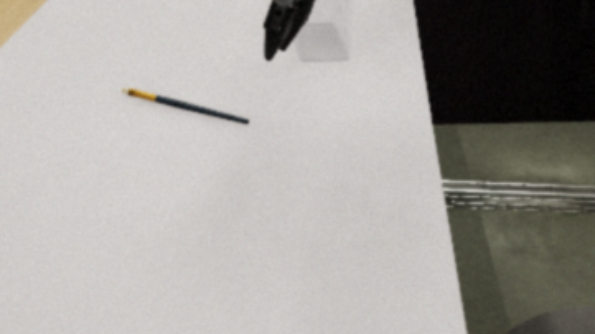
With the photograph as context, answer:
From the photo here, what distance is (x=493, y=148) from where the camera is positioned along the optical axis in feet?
7.803

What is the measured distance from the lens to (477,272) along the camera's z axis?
187.3 centimetres

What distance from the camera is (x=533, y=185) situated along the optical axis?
210.2 cm

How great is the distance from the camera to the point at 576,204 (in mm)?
2075

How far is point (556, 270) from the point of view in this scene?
1878 mm

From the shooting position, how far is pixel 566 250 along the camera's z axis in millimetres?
1944

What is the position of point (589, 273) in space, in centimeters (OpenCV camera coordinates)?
(61.4, 22.6, 186.7)

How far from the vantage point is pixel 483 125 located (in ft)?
8.216

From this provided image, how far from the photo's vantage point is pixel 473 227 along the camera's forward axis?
2.027m

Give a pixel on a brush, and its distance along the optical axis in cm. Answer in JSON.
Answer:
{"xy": [200, 109], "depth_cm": 92.7}

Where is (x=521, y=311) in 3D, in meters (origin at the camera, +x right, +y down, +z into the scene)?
(0.441, 0.285, 1.753)
